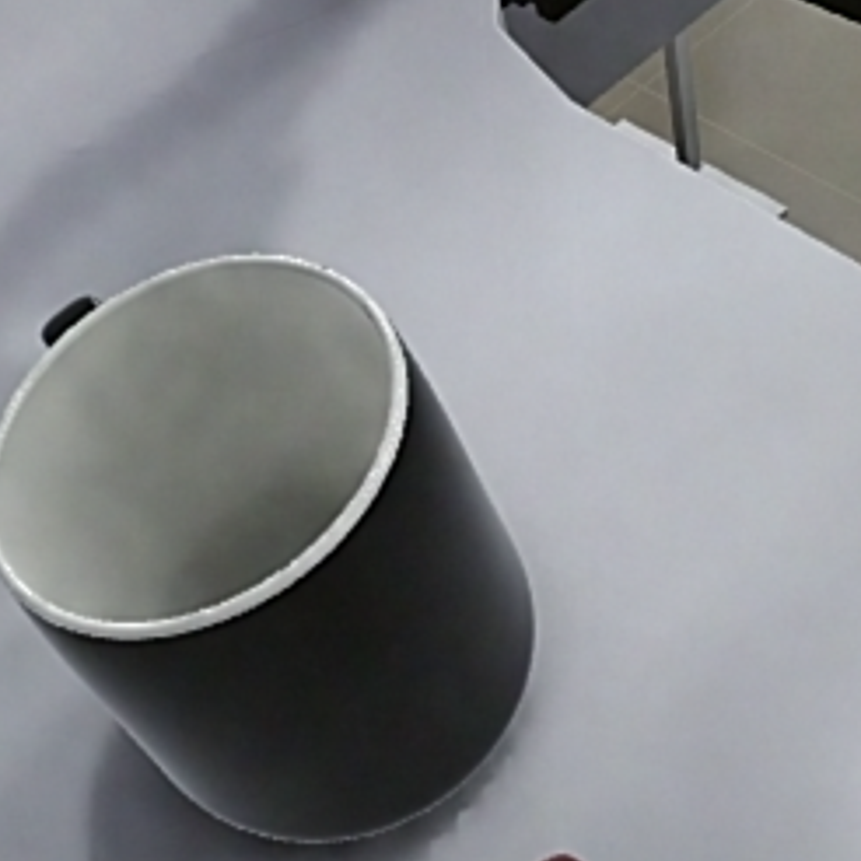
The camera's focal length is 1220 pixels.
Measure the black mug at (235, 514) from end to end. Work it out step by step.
True span ≈ 11.9 cm
Edges: (107, 301), (416, 815)
Apparent span = sqrt((416 - 107)^2 + (815 - 301)^2) = 600 px
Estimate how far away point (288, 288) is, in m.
0.234
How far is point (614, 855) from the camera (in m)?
0.242
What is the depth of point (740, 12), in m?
1.418
